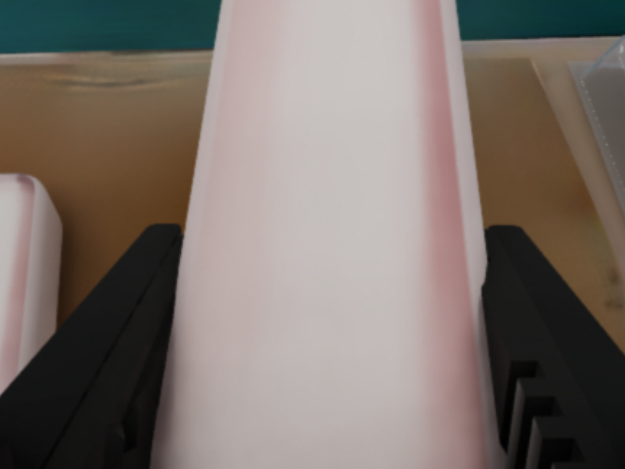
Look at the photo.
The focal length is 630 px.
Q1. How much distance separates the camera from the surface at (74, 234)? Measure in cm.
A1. About 27.9 centimeters

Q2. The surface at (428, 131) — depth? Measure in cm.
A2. About 6.1 centimeters

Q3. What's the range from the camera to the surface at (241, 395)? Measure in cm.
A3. About 4.8 centimeters

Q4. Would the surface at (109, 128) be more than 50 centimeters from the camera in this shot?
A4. No

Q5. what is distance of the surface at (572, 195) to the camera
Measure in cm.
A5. About 31.9 centimeters

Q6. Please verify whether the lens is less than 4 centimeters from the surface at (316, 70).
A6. No

